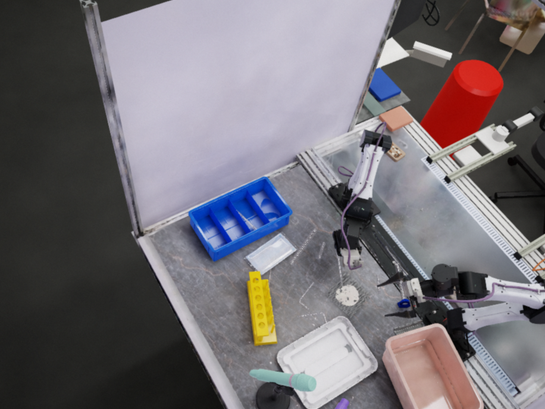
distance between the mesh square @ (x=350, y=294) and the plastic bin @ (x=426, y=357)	1 foot
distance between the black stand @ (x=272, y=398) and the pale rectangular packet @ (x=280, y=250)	2 feet
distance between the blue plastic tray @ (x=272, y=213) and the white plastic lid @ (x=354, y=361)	2 feet
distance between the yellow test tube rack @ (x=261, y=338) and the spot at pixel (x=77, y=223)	5 feet
